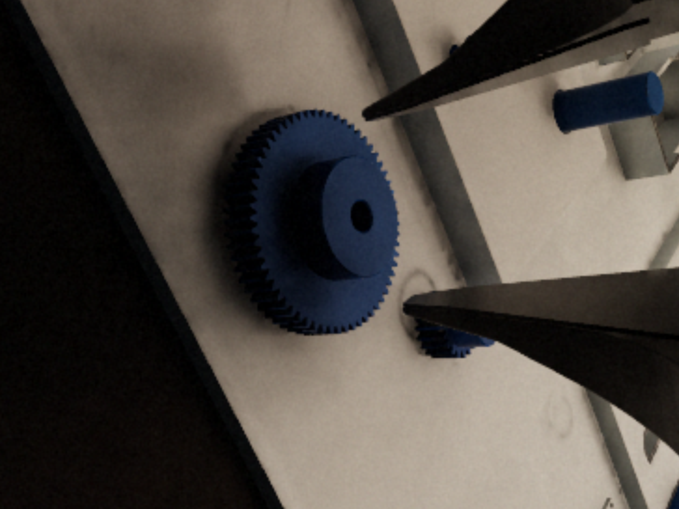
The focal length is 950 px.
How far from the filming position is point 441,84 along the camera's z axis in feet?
0.677

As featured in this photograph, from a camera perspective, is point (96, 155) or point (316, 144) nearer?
point (96, 155)

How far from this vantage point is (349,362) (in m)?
0.278

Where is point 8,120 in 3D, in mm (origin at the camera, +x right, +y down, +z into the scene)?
(-73, -29, 208)

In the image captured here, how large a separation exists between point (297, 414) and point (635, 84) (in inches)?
6.95

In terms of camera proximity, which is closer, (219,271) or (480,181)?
(219,271)

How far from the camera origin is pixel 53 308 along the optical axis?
212 millimetres

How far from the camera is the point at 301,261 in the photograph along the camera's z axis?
0.251m

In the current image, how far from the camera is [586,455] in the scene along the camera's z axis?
15.14 inches

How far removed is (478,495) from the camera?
1.059 feet

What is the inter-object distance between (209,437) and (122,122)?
0.082 m

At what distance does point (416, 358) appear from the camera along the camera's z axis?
303 millimetres

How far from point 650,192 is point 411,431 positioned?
0.729 ft

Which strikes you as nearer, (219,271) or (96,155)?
(96,155)

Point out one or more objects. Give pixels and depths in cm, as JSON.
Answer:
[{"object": "blue cylindrical peg", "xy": [635, 88], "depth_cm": 34.0}, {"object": "large blue gear", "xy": [323, 183], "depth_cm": 24.5}]

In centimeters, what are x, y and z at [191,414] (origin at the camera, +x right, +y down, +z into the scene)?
(-3.7, 4.0, 24.0)

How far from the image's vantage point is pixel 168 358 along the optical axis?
9.29 inches

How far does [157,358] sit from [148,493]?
0.032m
